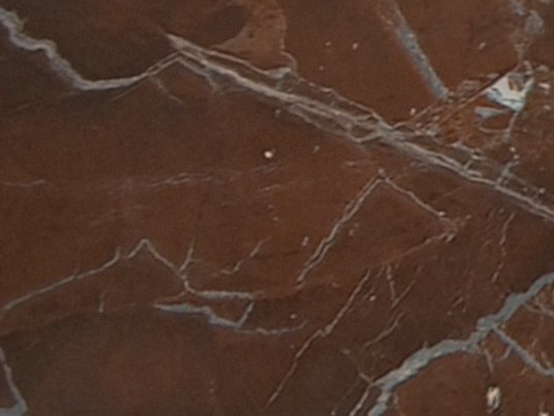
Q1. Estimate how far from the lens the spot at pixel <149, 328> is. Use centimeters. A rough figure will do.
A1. Somewhere near 27 centimeters.

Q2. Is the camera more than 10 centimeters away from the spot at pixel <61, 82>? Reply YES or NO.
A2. YES

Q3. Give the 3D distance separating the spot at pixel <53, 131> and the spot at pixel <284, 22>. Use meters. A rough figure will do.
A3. Best guess: 0.07 meters.

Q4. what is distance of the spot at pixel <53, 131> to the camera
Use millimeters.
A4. 283 millimeters or so.

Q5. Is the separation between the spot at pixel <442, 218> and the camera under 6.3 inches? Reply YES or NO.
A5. NO

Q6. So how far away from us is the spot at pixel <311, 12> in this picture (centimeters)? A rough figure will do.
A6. 28 centimeters.

